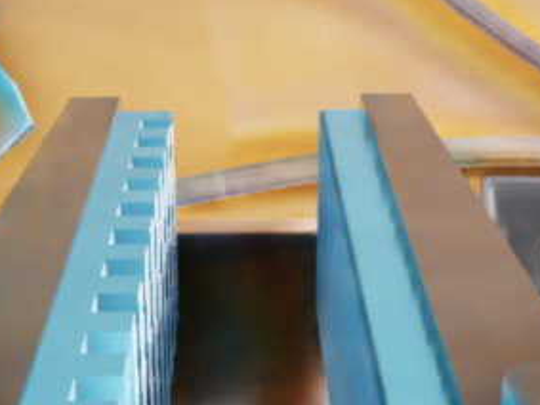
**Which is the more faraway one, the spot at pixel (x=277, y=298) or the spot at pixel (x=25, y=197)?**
the spot at pixel (x=277, y=298)

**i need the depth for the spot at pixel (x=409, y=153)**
around 0.076 m

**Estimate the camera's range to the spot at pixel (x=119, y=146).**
around 0.078 m

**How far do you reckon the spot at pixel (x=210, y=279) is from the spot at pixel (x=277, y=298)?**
around 0.005 m

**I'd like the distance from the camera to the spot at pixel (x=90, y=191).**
around 0.070 m

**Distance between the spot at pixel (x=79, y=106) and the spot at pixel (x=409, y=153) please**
around 0.024 m

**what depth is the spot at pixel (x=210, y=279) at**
around 0.093 m

